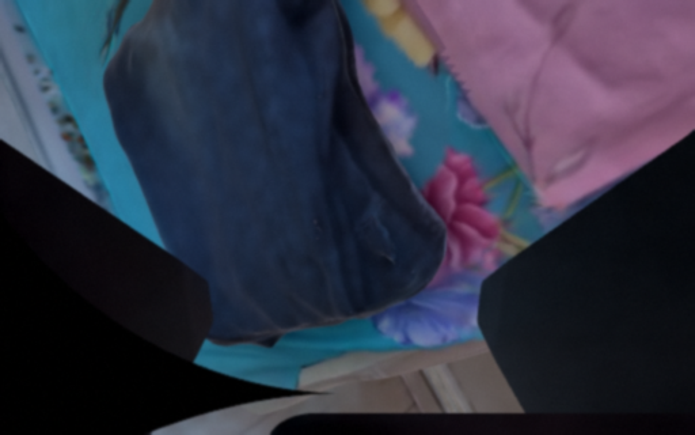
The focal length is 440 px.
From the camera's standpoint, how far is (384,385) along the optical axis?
33.55 inches

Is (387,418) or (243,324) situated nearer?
(387,418)

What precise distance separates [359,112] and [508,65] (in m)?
0.088

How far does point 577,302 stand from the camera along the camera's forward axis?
64 mm

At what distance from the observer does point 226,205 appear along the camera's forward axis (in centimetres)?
30.3

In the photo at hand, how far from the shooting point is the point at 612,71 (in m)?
0.171

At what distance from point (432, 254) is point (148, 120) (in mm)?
250

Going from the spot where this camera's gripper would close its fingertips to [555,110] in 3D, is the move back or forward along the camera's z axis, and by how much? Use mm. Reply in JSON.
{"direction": "forward", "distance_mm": 80}

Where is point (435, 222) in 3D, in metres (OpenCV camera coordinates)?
(0.049, 0.003, 0.245)

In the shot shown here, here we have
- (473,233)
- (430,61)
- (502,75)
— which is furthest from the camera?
(473,233)

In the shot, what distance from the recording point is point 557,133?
189 millimetres

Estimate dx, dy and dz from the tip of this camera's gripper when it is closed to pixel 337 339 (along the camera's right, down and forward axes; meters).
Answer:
(-0.008, 0.079, 0.250)

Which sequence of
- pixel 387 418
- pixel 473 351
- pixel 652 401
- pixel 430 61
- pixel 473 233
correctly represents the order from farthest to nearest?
pixel 473 351 > pixel 473 233 > pixel 430 61 > pixel 652 401 > pixel 387 418

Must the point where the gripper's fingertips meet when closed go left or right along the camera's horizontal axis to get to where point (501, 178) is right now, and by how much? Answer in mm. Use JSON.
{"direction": "right", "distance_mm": 77}

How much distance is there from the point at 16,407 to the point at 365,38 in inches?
10.24

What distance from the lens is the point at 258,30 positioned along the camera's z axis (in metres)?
0.229

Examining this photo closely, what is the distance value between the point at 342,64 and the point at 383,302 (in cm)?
13.5

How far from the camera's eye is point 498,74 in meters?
0.198

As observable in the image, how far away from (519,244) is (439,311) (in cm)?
8.2

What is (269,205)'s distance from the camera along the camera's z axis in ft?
0.868

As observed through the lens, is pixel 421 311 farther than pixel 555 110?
Yes

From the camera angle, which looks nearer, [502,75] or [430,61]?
[502,75]

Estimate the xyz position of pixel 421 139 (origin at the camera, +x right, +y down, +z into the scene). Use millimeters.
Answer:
(41, -43, 243)

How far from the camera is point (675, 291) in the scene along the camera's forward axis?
0.046m

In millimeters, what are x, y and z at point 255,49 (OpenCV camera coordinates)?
(-49, -90, 234)

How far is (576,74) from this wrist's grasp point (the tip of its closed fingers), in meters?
0.142

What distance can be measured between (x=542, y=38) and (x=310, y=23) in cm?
12.0
